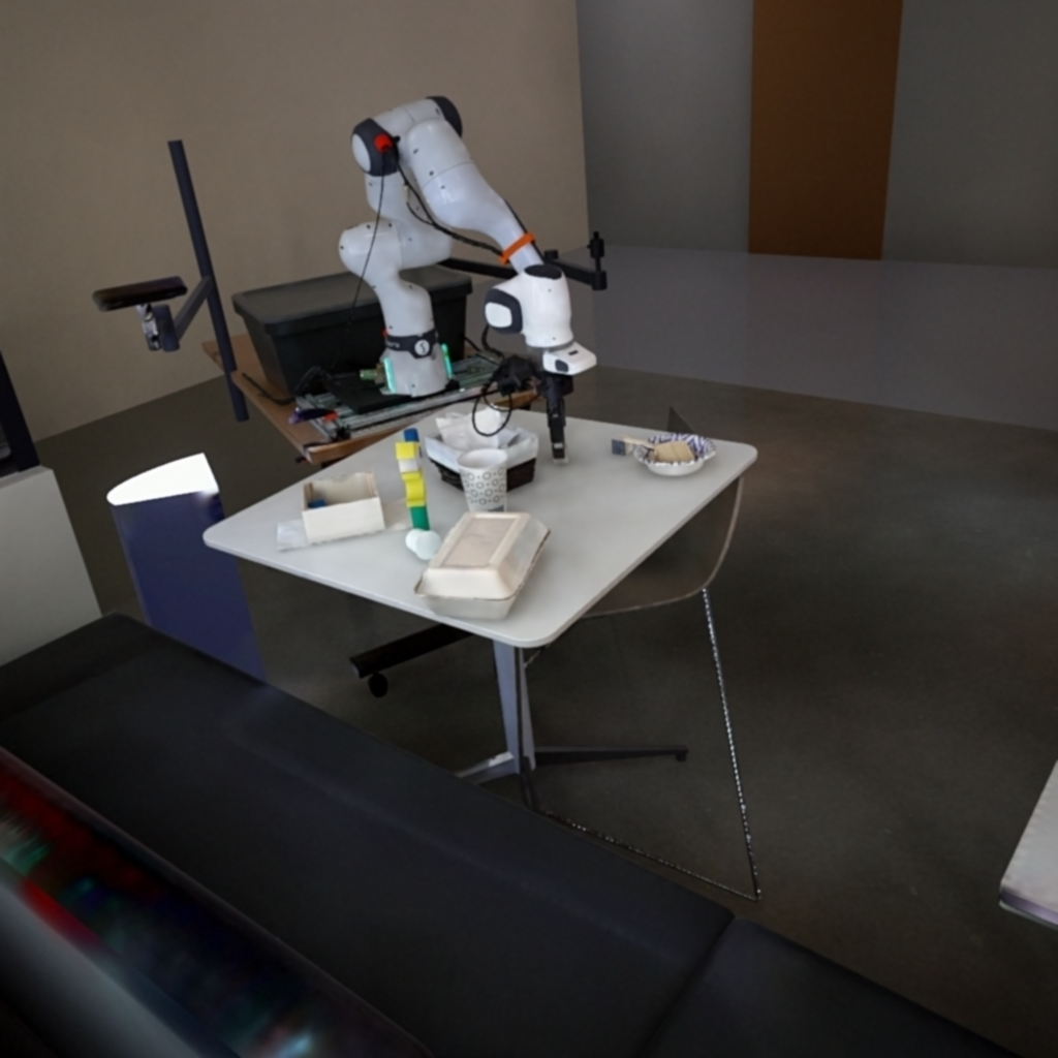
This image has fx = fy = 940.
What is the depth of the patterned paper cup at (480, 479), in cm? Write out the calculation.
Actual size ≈ 7.4 cm
Endpoints: (461, 479), (506, 480)
Apparent size = sqrt((506 - 461)^2 + (480 - 479)^2) = 45 px
Depth = focal length * actual size / apparent size = 940 * 7.4 / 45 = 154.6 cm
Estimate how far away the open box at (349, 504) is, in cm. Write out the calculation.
Actual size ≈ 13.1 cm
Endpoints: (302, 514), (380, 499)
Apparent size = sqrt((380 - 302)^2 + (514 - 499)^2) = 79 px
Depth = focal length * actual size / apparent size = 940 * 13.1 / 79 = 155.9 cm
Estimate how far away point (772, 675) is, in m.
2.369
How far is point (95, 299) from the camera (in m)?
1.714
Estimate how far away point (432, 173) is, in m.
1.696
